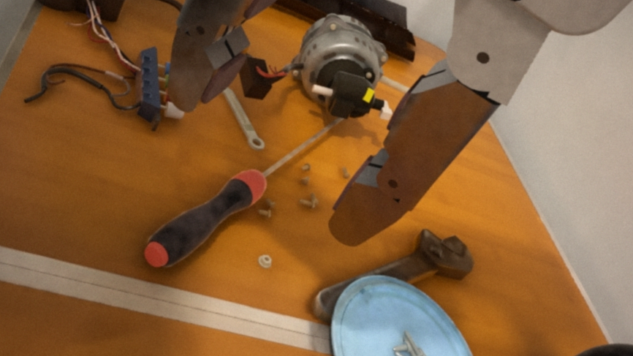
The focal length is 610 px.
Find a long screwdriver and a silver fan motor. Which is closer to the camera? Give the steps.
Long screwdriver: pixel (168, 250), depth ~ 37.4 cm
Silver fan motor: pixel (326, 55), depth ~ 60.7 cm
Compare the depths: 37.4 < 60.7
Closer: long screwdriver
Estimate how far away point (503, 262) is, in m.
0.593
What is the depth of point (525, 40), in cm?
21.6
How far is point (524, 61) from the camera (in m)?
0.220
